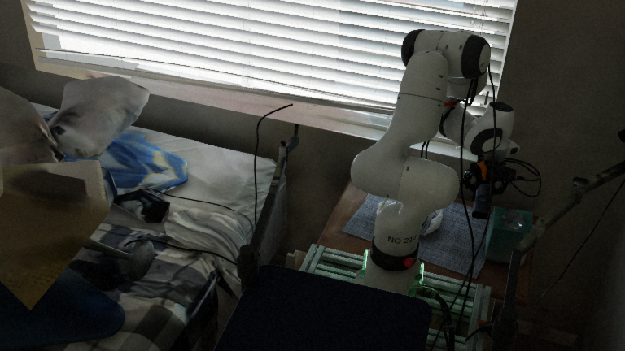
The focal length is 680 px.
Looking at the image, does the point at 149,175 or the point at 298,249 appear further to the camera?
the point at 298,249

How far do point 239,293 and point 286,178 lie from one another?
2.371 feet

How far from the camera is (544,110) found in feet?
7.046

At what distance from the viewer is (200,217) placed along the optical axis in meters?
2.182

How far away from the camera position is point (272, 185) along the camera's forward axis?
1661 mm

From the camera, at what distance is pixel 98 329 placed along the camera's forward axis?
1.732 m

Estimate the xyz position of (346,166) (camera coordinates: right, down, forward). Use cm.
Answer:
(12.6, -3.5, 252.8)

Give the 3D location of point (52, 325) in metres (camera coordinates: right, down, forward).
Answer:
(-0.665, 0.384, 1.738)

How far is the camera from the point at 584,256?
7.834 feet

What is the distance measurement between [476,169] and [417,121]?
1.760ft

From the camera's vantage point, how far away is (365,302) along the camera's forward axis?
1.412 metres

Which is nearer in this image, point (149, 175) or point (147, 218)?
point (147, 218)

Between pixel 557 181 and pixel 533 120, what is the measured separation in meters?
0.241

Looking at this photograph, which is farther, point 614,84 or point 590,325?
point 590,325

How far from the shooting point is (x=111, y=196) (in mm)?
2171

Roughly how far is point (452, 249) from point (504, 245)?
164 millimetres

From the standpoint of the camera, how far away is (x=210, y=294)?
6.486ft
